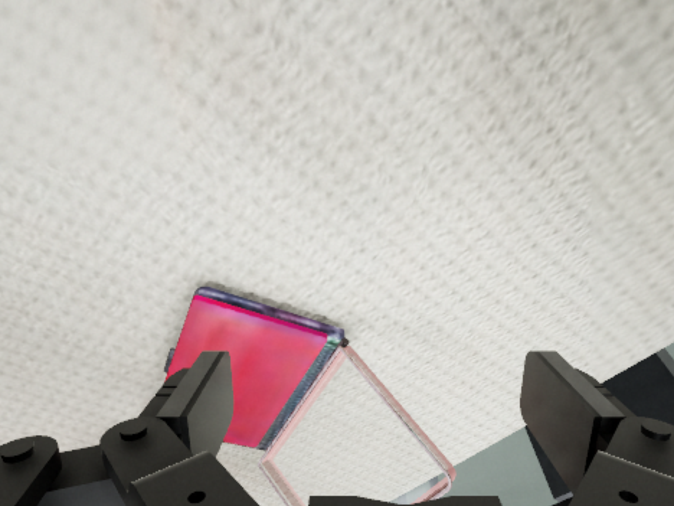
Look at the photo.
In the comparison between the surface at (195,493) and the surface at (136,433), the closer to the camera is the surface at (195,493).
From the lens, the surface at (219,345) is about 9.4 in away.
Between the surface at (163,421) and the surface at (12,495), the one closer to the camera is the surface at (12,495).
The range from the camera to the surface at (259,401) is 10.5 in.
